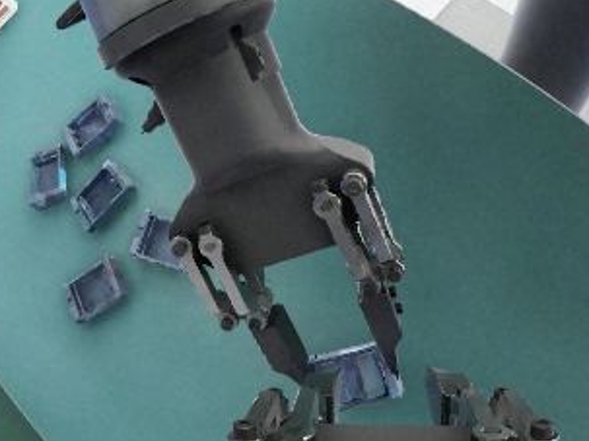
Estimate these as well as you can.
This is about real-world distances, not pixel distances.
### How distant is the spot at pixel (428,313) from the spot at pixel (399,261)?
97mm.

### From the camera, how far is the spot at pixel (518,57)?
502mm.

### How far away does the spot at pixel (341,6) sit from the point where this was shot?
354mm.

